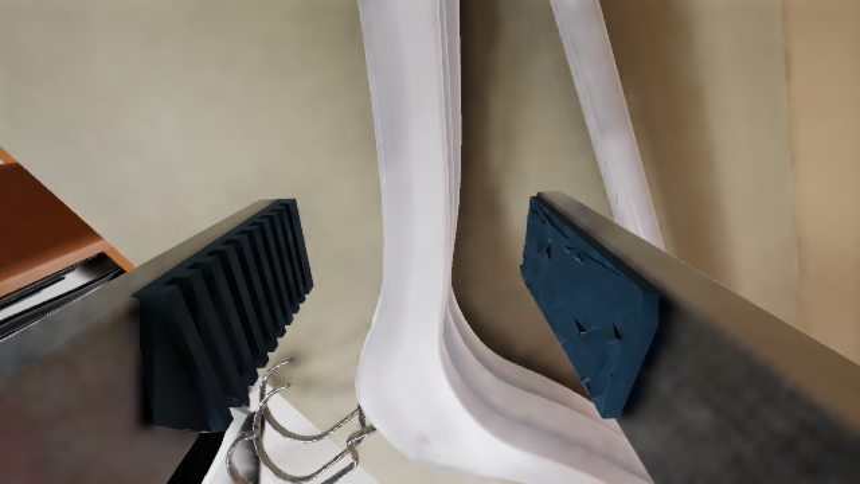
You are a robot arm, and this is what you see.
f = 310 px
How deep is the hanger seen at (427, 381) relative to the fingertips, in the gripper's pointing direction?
2.8 centimetres
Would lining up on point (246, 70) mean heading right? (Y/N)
N
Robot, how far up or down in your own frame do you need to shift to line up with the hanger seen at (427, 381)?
7.9 centimetres down
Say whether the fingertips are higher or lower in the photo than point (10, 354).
higher
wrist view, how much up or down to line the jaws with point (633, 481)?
17.4 centimetres down
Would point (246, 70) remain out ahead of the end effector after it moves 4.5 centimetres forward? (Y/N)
Y
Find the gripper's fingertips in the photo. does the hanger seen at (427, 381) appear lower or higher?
lower
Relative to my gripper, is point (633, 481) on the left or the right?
right
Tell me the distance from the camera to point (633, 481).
18.4 centimetres
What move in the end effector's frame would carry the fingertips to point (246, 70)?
7.1 centimetres left; 4.4 centimetres up; 7.8 centimetres forward
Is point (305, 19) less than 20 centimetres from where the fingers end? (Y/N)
Y
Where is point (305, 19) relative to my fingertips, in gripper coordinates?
4.3 centimetres left; 6.2 centimetres up; 7.8 centimetres forward
